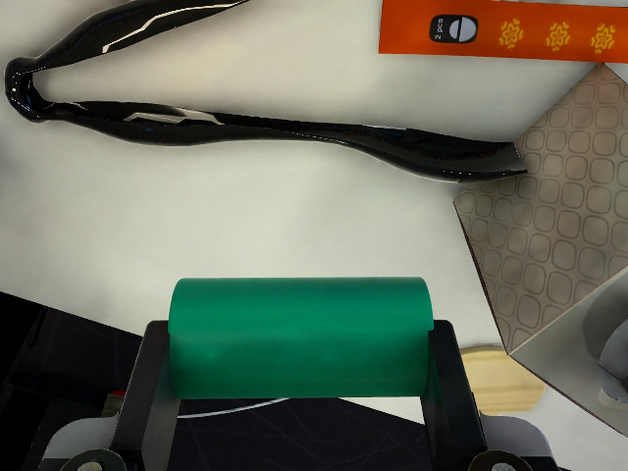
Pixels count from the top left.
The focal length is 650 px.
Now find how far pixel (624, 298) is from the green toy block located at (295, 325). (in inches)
6.6 inches.
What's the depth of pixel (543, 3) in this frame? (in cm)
31.7 centimetres.
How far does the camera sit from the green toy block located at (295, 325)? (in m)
0.145 metres.
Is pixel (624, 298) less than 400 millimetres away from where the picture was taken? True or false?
True.
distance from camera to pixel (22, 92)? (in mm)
336 millimetres.
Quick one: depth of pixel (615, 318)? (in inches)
10.3 inches.
